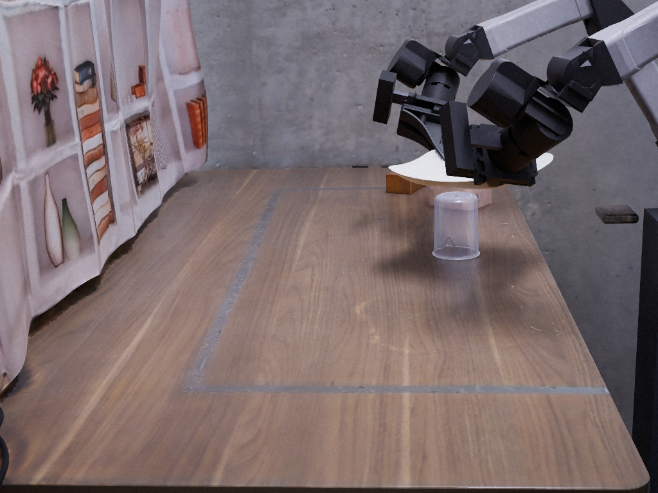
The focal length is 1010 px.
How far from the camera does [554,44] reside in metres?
2.23

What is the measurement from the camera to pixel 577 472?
926mm

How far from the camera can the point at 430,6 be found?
223.5 centimetres

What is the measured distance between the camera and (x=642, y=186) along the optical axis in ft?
7.53

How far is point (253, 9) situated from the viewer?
226.8 centimetres

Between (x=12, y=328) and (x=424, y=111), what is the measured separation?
2.531 feet

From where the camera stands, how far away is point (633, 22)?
1191 mm

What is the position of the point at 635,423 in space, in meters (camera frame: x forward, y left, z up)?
(1.980, -0.599, -0.347)

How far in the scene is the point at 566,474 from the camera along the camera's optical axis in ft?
3.03

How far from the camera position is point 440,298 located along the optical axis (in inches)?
55.73

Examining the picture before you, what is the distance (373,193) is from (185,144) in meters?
0.41

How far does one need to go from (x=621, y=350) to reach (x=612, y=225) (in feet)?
1.01

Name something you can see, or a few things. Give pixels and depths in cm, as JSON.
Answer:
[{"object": "clear measuring cup", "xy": [455, 233], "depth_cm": 158.3}]

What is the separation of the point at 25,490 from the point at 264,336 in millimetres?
420

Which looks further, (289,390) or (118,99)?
(118,99)

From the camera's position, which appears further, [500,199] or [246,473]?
[500,199]

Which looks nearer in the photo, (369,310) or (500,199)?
(369,310)

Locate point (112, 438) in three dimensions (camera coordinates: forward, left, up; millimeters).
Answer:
(1024, 219, -195)
